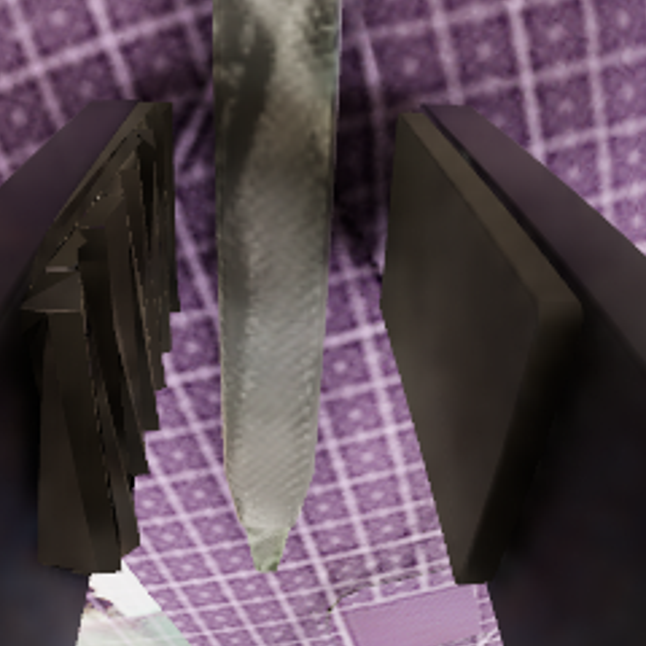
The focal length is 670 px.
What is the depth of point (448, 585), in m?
0.13
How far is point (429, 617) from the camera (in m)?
0.14
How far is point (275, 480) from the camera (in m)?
0.10
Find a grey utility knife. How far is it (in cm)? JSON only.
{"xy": [275, 337], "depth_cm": 8.7}
